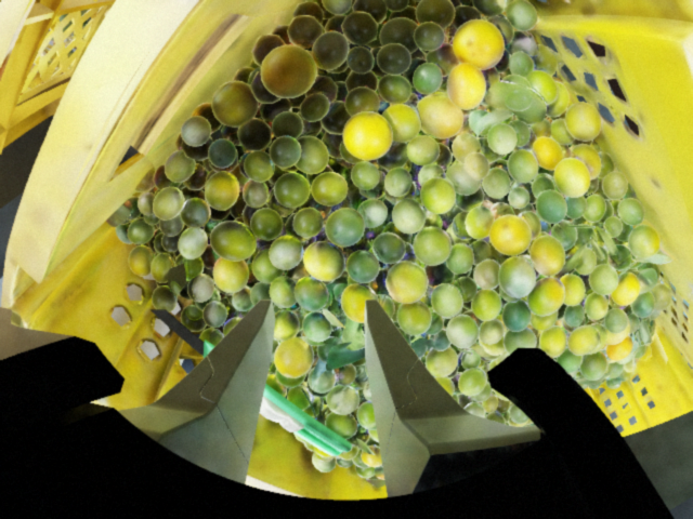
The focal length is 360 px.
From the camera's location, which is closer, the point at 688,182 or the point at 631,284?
the point at 688,182

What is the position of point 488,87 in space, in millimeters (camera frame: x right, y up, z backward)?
(81, 98, -176)

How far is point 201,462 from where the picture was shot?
2.64 inches

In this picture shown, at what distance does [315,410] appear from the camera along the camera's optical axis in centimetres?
26.4

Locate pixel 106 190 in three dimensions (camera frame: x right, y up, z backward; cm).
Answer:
(-11.2, 3.2, -13.9)

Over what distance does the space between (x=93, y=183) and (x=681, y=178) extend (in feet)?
0.874

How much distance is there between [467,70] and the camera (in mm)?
160

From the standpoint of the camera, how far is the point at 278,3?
13.6 cm

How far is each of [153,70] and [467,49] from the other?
0.492 feet

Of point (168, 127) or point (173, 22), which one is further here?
point (168, 127)

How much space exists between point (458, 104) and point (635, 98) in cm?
9.6

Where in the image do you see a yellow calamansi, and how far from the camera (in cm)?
(230, 274), 22.1 cm

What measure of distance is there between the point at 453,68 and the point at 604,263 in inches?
6.45

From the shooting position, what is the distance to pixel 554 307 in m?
0.191

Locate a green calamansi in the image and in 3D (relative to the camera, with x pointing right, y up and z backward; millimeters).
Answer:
(448, 301), at (61, -25, -205)

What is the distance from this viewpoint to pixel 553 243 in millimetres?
185

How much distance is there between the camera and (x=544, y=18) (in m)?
0.162

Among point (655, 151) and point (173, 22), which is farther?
point (655, 151)

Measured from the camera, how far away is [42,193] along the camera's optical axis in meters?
0.101
